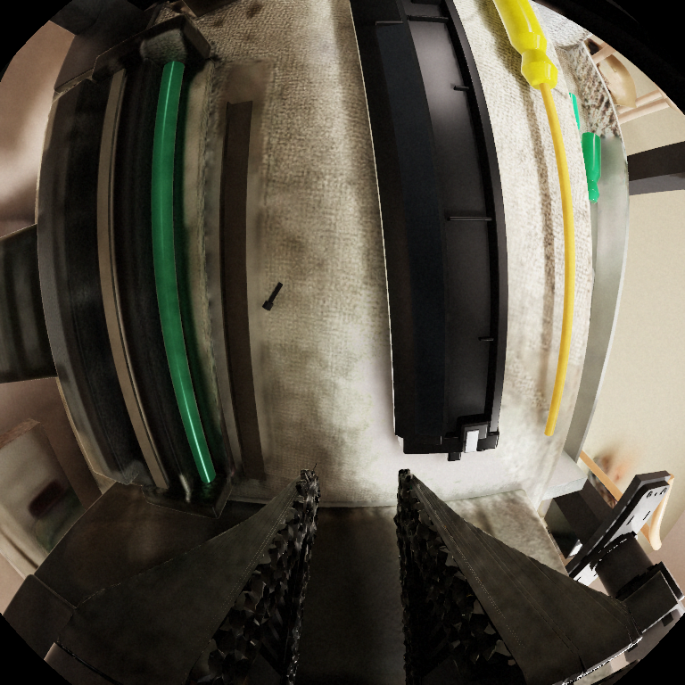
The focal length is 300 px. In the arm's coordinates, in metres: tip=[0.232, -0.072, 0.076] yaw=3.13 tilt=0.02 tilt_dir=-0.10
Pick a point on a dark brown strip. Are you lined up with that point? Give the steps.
Dark brown strip: pixel (242, 111)
Where the gripper would land: (360, 389)
Gap right in the picture: about -0.064 m
Gap up in the picture: about 0.153 m
Picture right, in the arm's axes = (cos(yaw), sin(yaw)) = (cos(3.13), sin(3.13)) = (-1.000, 0.012)
Picture up, in the arm's axes = (-sin(yaw), cos(yaw)) = (-0.012, -1.000)
Move = gap right * picture right + gap up * picture up = -0.064 * (-1.000, 0.012) + 0.153 * (-0.012, -1.000) = (0.062, -0.154) m
New position = tip + move = (0.232, -0.072) + (0.062, -0.154) = (0.294, -0.226) m
Length of the move = sqrt(0.062^2 + (-0.154)^2) = 0.166 m
Lined up (within 0.02 m)? 0.166 >= 0.02, so no
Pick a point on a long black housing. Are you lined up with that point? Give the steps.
Long black housing: pixel (408, 75)
Where the gripper would land: (360, 389)
Gap right in the picture: about 0.019 m
Gap up in the picture: about 0.154 m
Picture right, in the arm's axes = (cos(yaw), sin(yaw)) = (cos(3.13), sin(3.13)) = (-1.000, 0.012)
Picture up, in the arm's axes = (-sin(yaw), cos(yaw)) = (-0.012, -1.000)
Move = gap right * picture right + gap up * picture up = 0.019 * (-1.000, 0.012) + 0.154 * (-0.012, -1.000) = (-0.021, -0.154) m
New position = tip + move = (0.232, -0.072) + (-0.021, -0.154) = (0.211, -0.226) m
Length of the move = sqrt((-0.021)^2 + (-0.154)^2) = 0.155 m
Lined up (within 0.02 m)? 0.155 >= 0.02, so no
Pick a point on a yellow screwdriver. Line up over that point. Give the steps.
Yellow screwdriver: pixel (532, 65)
Where the gripper would land: (360, 389)
Gap right in the picture: about 0.090 m
Gap up in the picture: about 0.185 m
Picture right, in the arm's axes = (cos(yaw), sin(yaw)) = (cos(3.13), sin(3.13)) = (-1.000, 0.012)
Picture up, in the arm's axes = (-sin(yaw), cos(yaw)) = (-0.012, -1.000)
Move = gap right * picture right + gap up * picture up = 0.090 * (-1.000, 0.012) + 0.185 * (-0.012, -1.000) = (-0.092, -0.184) m
New position = tip + move = (0.232, -0.072) + (-0.092, -0.184) = (0.140, -0.256) m
Length of the move = sqrt((-0.092)^2 + (-0.184)^2) = 0.206 m
Lined up before moving (within 0.02 m)? 0.206 >= 0.02, so no
